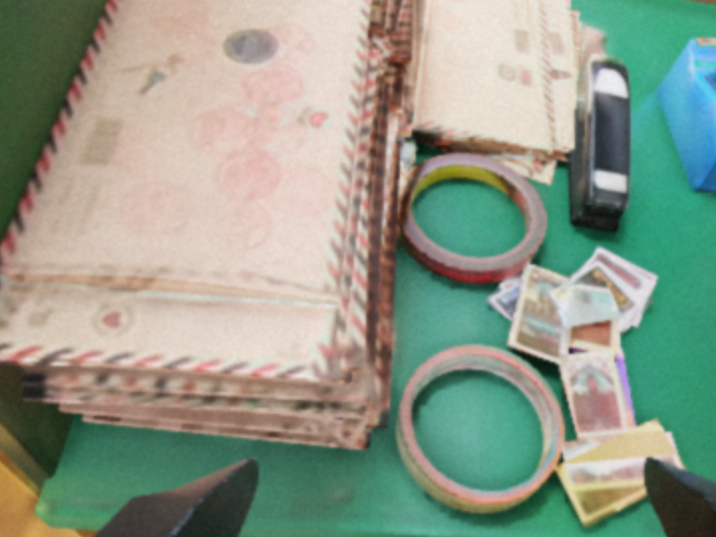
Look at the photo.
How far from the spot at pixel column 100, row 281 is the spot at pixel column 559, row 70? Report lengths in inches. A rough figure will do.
15
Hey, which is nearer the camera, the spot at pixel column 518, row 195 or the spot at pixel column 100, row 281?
spot at pixel column 100, row 281
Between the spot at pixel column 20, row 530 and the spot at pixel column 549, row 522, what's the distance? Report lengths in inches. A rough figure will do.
11
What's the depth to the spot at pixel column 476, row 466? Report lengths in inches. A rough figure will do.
14
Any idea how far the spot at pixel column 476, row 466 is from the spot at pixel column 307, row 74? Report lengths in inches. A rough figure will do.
8
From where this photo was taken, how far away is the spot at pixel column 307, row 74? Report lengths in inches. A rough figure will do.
13
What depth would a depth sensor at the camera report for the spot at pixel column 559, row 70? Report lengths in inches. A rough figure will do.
20
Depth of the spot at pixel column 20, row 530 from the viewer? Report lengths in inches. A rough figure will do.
16
